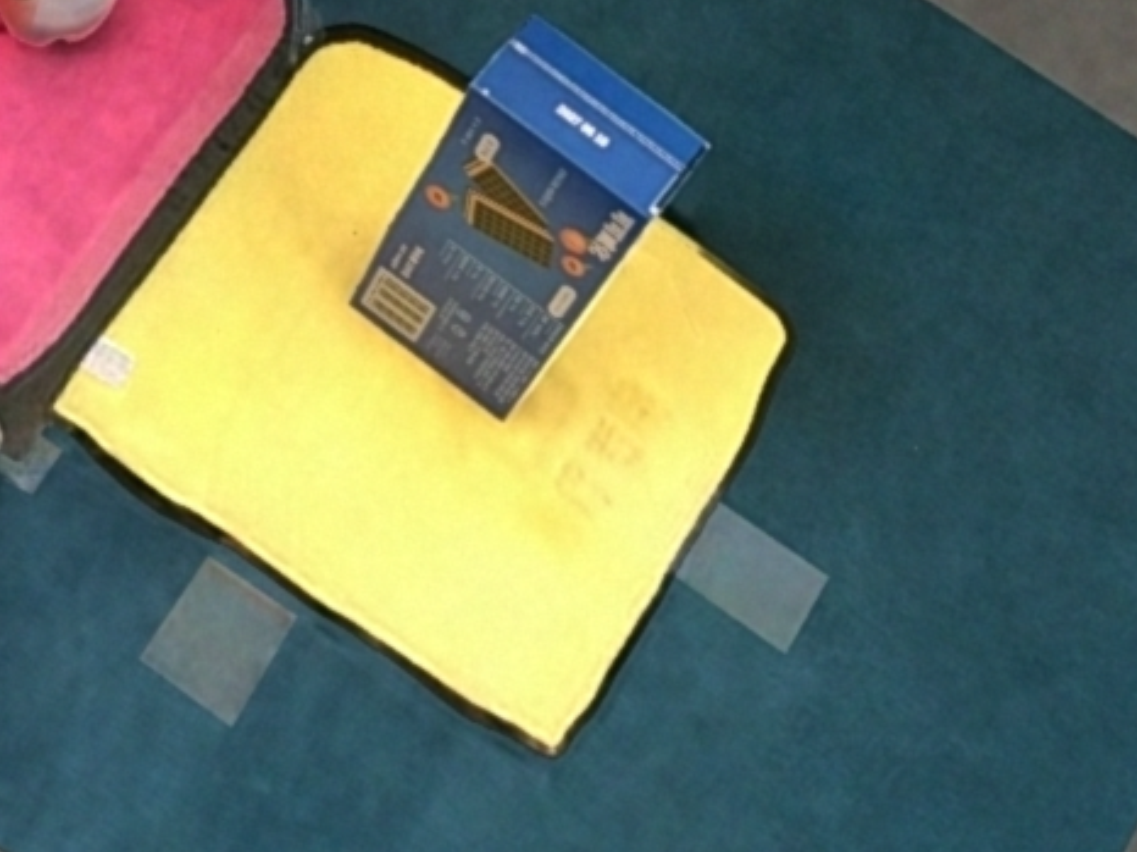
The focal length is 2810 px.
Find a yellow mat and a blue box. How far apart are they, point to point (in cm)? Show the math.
Yellow mat: at (269, 247), depth ≈ 141.7 cm
Blue box: at (572, 167), depth ≈ 122.1 cm
Offset across the image ≈ 12.9 cm
Depth offset = 141.7 - 122.1 = 19.6 cm
Straight-line distance = √(offset across the image² + depth offset²) = √(12.9² + 19.6²) = 23.5 cm
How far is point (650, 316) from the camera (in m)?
1.448
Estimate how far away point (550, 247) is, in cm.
127.4
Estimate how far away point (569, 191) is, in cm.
123.5
